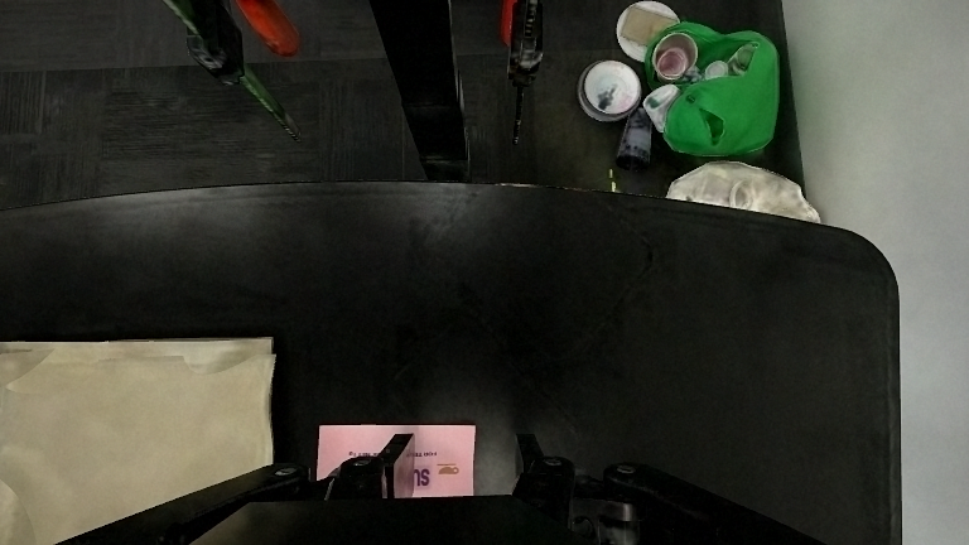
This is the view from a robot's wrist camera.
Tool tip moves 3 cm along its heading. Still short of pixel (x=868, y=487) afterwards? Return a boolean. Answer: False
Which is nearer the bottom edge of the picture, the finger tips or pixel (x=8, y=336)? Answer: The finger tips.
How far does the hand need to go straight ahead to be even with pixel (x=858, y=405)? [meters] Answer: Approximately 0.015 m.
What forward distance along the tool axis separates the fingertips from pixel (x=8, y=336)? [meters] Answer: Approximately 0.010 m.
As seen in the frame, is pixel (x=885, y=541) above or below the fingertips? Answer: Below.
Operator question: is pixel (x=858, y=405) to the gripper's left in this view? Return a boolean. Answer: False
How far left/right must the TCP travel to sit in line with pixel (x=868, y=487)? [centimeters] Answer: Right: 16.3 cm.
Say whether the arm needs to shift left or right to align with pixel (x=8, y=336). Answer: Left.
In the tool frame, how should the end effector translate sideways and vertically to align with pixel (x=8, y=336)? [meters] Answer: Left: 0.187 m; up: 0.046 m.
